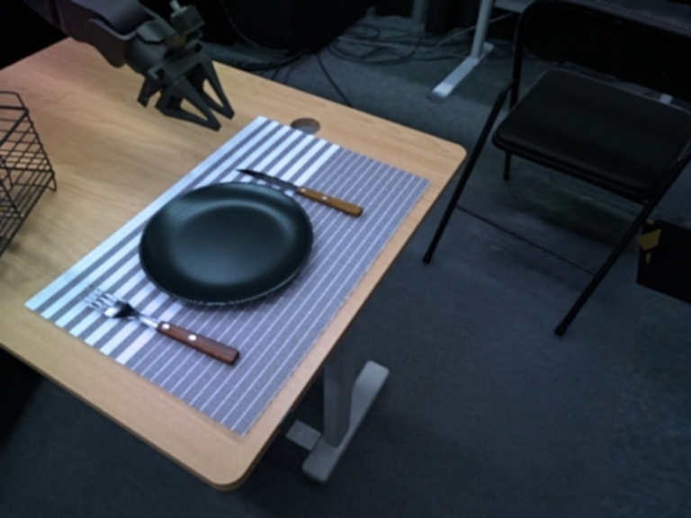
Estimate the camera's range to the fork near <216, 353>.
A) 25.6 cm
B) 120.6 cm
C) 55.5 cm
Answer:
C
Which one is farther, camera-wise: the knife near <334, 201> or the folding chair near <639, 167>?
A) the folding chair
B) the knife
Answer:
A
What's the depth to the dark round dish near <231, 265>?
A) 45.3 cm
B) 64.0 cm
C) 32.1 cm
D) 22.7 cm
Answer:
B
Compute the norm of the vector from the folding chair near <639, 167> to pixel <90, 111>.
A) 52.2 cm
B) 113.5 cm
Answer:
B
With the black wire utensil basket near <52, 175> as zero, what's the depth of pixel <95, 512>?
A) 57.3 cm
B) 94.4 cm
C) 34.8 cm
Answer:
C
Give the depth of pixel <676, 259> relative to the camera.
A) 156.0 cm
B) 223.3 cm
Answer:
A
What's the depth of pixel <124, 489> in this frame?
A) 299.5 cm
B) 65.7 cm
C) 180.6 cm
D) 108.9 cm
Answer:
D
